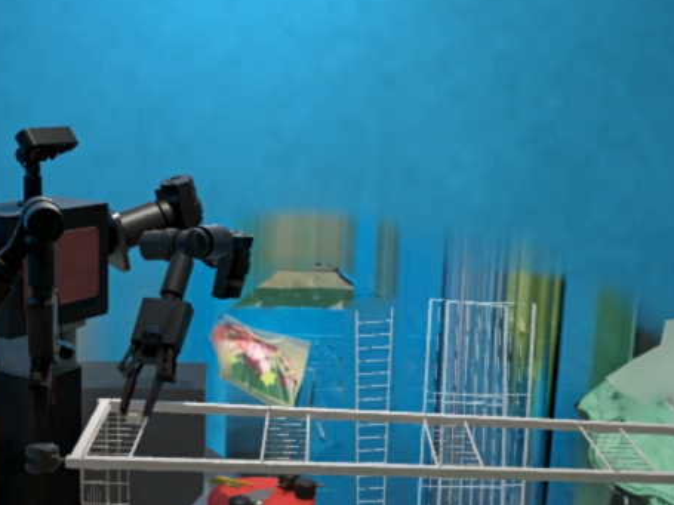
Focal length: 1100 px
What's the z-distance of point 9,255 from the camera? Roughly 5.8 ft.
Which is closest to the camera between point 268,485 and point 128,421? Point 128,421 sits closer.
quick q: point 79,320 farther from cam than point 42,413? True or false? True
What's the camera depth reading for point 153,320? About 6.8 ft.
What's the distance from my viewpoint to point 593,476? 6.0 ft from the camera.
